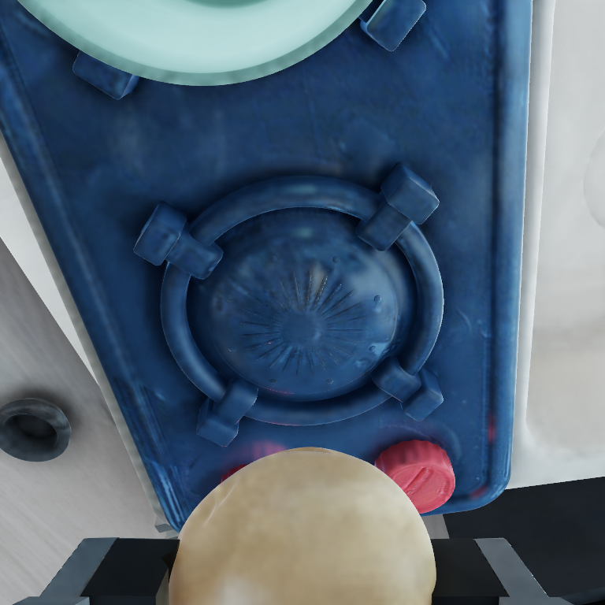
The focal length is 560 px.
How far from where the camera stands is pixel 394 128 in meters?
0.125

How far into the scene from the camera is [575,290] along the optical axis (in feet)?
0.718

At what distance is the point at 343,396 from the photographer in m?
0.160

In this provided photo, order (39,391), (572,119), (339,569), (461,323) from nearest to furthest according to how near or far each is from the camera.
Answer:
(339,569) → (461,323) → (572,119) → (39,391)

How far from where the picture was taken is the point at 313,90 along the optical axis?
12.0 centimetres

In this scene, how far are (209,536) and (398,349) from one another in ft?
0.295

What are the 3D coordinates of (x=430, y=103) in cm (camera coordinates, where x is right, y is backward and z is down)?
(2.8, -12.2, -4.3)

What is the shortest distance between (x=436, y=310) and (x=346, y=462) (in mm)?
74

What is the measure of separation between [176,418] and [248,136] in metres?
0.086

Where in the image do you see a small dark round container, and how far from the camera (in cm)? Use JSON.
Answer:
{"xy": [22, 439], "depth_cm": 30.7}

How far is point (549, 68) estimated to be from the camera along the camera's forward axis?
12.5 cm

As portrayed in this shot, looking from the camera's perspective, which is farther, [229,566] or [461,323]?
[461,323]

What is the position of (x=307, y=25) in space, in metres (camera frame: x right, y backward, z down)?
(0.001, -0.074, -0.036)

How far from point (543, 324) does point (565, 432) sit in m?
0.049

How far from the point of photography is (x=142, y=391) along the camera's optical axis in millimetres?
160

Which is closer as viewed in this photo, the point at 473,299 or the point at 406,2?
the point at 406,2

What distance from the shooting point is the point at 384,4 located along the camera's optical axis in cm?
10.3

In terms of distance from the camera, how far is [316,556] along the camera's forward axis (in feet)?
0.209
